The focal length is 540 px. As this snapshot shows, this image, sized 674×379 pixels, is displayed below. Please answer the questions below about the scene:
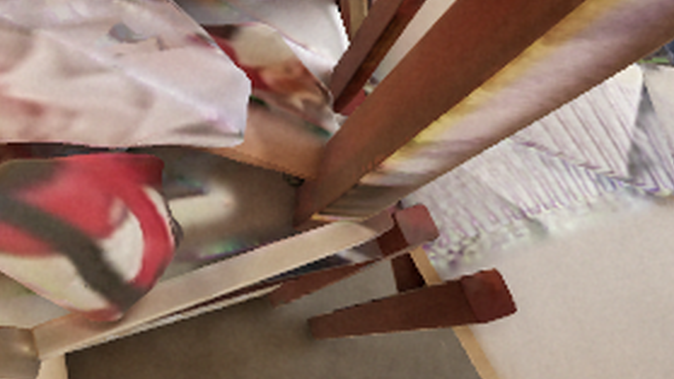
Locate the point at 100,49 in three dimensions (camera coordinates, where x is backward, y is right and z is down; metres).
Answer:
(-0.275, -0.132, -0.078)

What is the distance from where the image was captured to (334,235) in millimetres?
361

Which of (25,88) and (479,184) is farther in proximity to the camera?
(479,184)

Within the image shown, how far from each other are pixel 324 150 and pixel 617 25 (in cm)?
22.0

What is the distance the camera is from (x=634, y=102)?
0.604 meters

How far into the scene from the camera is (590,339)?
1.712 ft

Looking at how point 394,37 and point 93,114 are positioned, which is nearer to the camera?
point 93,114

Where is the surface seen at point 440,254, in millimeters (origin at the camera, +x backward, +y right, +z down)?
(-502, 75, 49)

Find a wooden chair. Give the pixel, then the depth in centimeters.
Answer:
(600,288), 54.0 centimeters

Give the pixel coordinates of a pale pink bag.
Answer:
[59, 92]

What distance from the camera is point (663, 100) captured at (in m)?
0.630

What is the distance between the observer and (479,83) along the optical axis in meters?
0.195

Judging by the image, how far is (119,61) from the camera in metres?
0.276

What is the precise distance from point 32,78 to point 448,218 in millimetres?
366

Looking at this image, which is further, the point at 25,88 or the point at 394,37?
the point at 394,37

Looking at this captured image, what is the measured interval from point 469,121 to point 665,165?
0.437m

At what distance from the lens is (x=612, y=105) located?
595 millimetres

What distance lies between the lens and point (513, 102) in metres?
0.204

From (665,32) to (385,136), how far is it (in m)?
0.121
